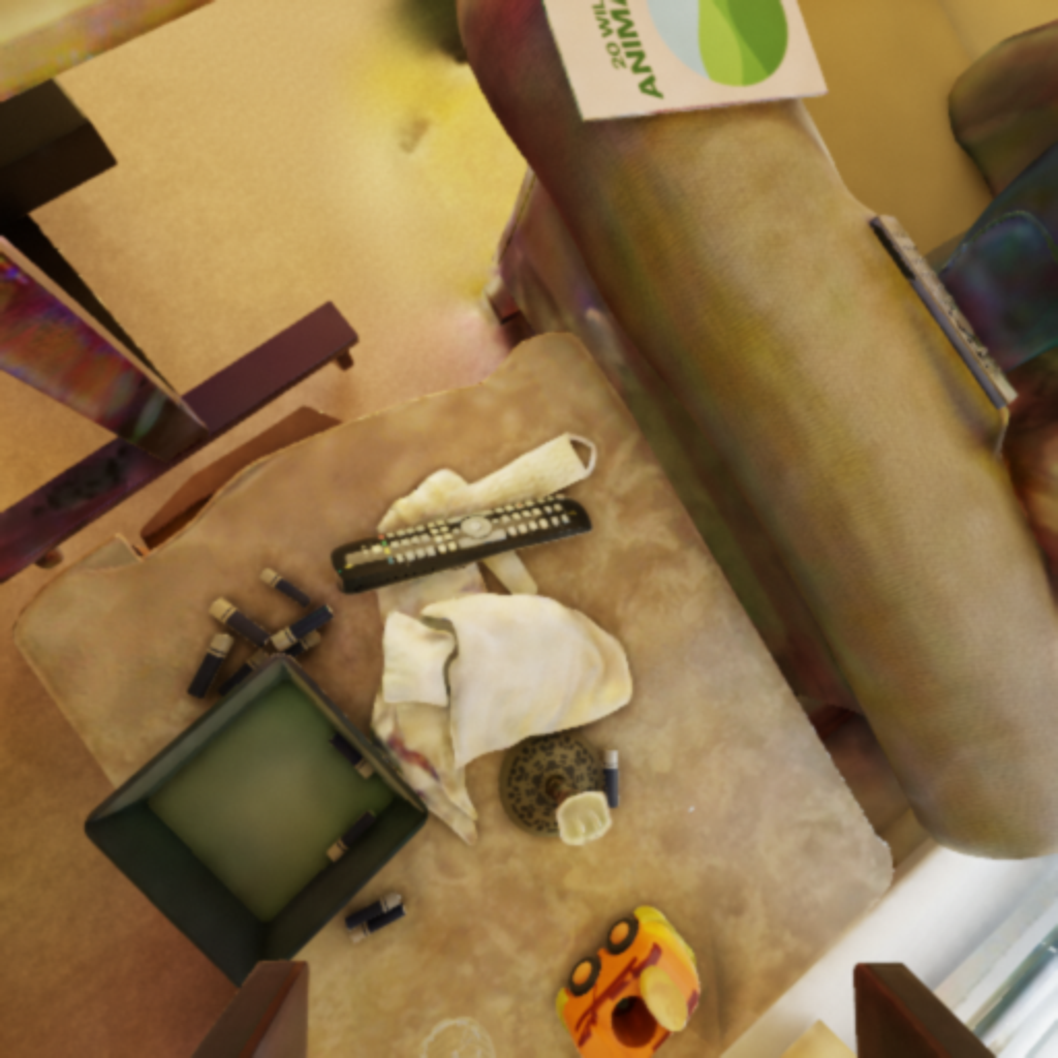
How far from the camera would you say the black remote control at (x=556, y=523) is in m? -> 0.526 m.
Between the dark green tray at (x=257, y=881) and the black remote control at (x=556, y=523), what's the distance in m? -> 0.369 m.
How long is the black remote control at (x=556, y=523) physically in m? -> 0.217 m.
